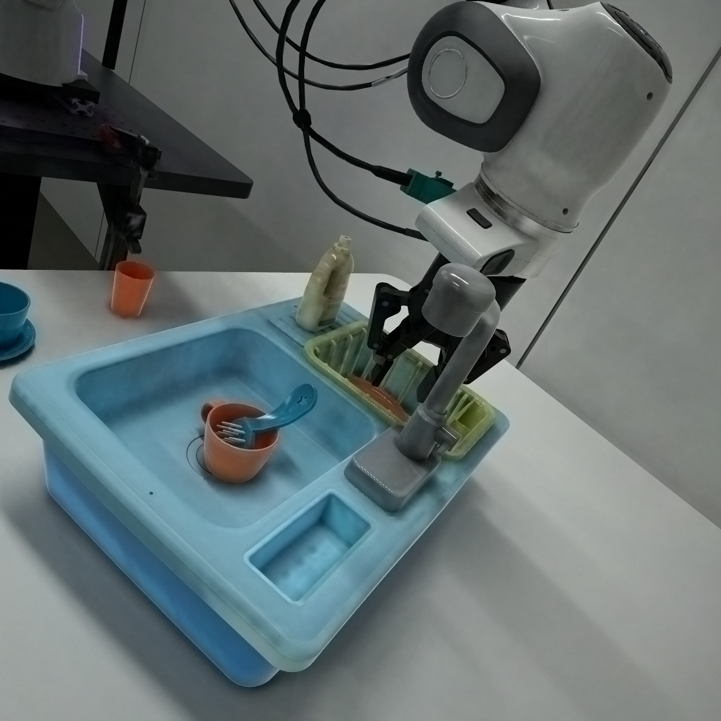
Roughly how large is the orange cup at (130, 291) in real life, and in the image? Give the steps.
Real span ≈ 6.3 cm
Endpoints: (125, 317), (136, 262)
Span in the image = √((136 - 125)² + (317 - 262)²) = 56 px
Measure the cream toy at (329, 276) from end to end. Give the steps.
Real span ≈ 10.0 cm
Endpoints: (311, 331), (344, 235)
Span in the image = √((344 - 311)² + (331 - 235)²) = 102 px
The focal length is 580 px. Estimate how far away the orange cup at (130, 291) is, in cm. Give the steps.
Distance = focal length · real span / span in the image = 580 · 6.3 / 56 = 65.2 cm
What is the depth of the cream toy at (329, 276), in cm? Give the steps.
Distance = focal length · real span / span in the image = 580 · 10.0 / 102 = 56.9 cm
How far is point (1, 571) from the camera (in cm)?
37.4
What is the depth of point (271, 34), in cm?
133.2
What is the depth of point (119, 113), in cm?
90.1
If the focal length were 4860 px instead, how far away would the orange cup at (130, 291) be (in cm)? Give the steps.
Distance = focal length · real span / span in the image = 4860 · 6.3 / 56 = 546.8 cm
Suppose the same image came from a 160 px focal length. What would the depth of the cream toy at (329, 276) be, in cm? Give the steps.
Distance = focal length · real span / span in the image = 160 · 10.0 / 102 = 15.7 cm
